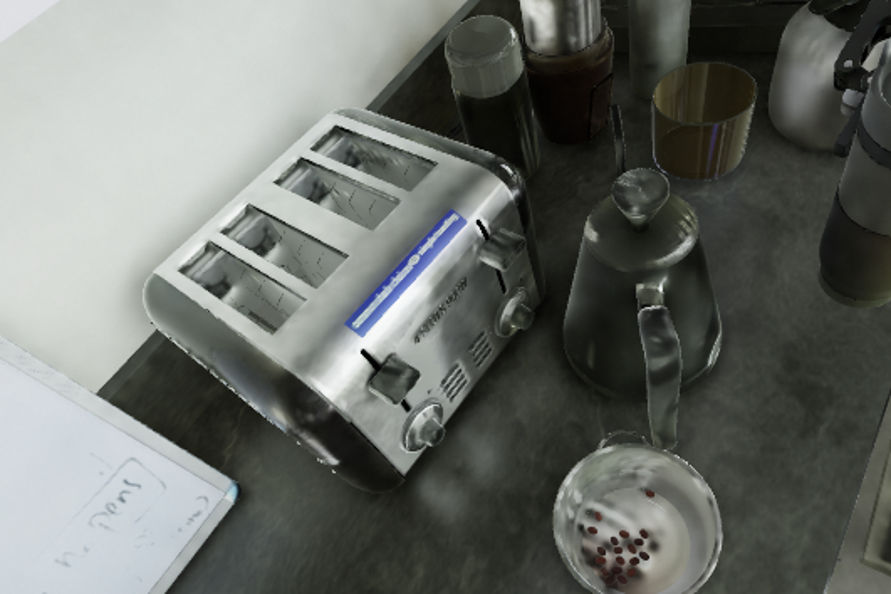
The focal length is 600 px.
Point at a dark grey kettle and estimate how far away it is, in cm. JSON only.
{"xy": [650, 321], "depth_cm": 43.4}
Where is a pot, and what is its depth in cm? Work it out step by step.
Pixel: (680, 522)
Edge pixels: (584, 587), (697, 473)
Span in the image = sqrt((697 - 584)**2 + (587 - 473)**2) = 161 px
True span ~ 12.0 cm
Distance from the camera = focal length * true span / span in the image = 600 * 12.0 / 161 = 44.7 cm
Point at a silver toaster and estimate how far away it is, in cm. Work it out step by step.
Pixel: (437, 267)
Edge pixels: (253, 409), (470, 146)
Span in the image = sqrt((470 - 253)**2 + (409 - 146)**2) = 341 px
True span ~ 27.5 cm
Distance from the camera = focal length * true span / span in the image = 600 * 27.5 / 341 = 48.4 cm
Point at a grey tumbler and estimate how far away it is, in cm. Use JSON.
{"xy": [873, 207], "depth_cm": 39.3}
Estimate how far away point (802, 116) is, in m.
0.650
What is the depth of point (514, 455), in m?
0.551
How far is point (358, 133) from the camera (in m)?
0.557
